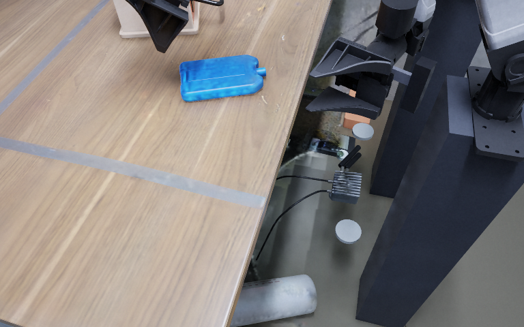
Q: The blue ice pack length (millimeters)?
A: roughly 142 mm
